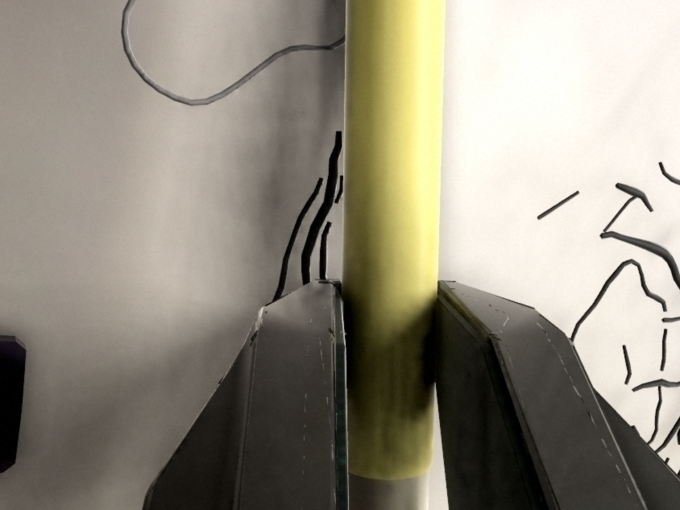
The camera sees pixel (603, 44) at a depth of 12.1 centimeters.
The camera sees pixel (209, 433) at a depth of 6.9 centimeters.
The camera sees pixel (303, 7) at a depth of 10.0 centimeters.
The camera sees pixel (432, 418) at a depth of 9.7 centimeters.
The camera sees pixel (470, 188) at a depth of 11.7 centimeters.
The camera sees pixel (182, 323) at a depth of 10.2 centimeters.
